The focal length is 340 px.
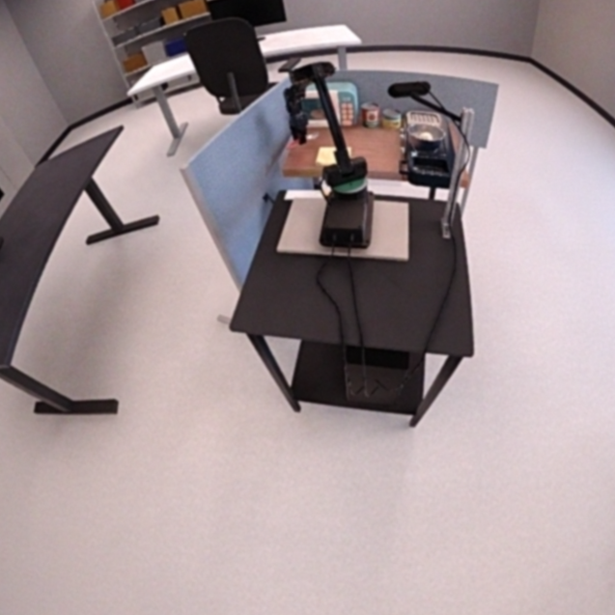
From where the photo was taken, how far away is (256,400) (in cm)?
138.2

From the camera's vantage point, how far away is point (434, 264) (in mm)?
764

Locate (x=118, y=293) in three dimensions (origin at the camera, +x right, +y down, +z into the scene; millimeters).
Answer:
(-1143, -94, 1841)

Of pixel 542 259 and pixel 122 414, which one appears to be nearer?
pixel 122 414

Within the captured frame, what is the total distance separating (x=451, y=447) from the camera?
1.16 m

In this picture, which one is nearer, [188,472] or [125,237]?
[188,472]

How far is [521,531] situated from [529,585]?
0.800ft

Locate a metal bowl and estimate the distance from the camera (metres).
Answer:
[416, 129], 0.962 metres

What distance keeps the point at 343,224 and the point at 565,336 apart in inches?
52.66

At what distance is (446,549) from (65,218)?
1.99 metres

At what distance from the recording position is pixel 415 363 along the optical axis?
1.19 metres

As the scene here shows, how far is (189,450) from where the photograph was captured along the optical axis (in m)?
1.29

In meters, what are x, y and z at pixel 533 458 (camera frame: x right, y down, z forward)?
(0.918, 0.595, 1.068)

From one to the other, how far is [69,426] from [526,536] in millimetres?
2185

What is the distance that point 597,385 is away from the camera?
45.69 inches

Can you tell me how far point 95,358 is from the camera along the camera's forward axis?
5.288 ft

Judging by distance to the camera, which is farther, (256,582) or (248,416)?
(248,416)

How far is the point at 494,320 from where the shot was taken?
56.22 inches
